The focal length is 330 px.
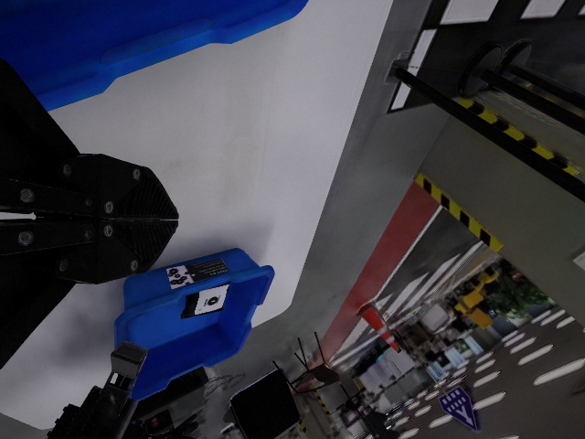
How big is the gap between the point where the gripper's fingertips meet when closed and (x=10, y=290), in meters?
0.09

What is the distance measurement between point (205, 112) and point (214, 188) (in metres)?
0.11

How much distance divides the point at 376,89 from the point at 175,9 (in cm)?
158.9

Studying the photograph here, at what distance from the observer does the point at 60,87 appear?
0.19 meters

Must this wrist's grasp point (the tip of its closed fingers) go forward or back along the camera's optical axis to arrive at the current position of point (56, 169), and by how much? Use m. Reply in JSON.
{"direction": "back", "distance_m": 0.089}

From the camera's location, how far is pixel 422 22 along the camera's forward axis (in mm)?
1491

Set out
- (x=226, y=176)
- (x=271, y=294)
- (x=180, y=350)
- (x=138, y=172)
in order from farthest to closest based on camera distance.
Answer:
(x=271, y=294)
(x=180, y=350)
(x=226, y=176)
(x=138, y=172)

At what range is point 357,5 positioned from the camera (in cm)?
35.6

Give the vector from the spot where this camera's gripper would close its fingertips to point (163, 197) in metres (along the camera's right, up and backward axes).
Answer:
(0.011, 0.012, 0.018)

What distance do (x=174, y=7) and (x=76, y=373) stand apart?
620mm

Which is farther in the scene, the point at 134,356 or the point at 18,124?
the point at 134,356

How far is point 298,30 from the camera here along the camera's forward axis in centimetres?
34.0

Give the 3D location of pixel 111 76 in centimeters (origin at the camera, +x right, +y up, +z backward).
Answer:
(-11.6, 9.1, -20.9)

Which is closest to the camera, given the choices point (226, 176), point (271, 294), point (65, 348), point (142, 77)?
point (142, 77)

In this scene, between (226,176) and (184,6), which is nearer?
(184,6)

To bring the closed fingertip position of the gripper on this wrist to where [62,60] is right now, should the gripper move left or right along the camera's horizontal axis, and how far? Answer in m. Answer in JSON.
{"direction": "left", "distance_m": 0.063}

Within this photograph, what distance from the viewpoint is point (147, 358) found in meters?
0.64

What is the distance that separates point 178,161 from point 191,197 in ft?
0.20

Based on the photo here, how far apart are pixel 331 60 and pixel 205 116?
0.543 feet

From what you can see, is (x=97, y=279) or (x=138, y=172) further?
(x=138, y=172)

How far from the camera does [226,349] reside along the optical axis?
71.2cm

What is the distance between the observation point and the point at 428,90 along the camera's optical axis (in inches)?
58.55

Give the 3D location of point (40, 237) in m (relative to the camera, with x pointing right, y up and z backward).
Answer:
(-0.073, -0.005, -0.094)

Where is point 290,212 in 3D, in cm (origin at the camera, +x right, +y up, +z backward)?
(-0.4, 1.2, -58.0)

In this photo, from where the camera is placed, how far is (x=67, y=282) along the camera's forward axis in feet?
0.37

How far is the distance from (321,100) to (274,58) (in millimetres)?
98

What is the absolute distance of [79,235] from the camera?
110mm
